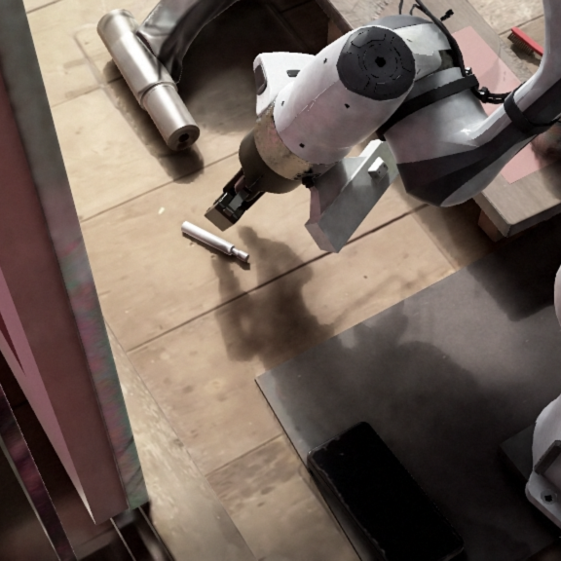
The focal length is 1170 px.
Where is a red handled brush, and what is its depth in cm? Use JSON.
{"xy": [516, 36], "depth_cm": 149.8}
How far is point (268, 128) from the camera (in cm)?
110.1
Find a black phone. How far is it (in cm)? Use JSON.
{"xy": [377, 483], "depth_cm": 113.4}
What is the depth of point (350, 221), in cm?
115.7
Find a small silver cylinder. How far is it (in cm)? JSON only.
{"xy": [197, 233], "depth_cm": 131.0}
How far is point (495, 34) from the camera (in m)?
1.38
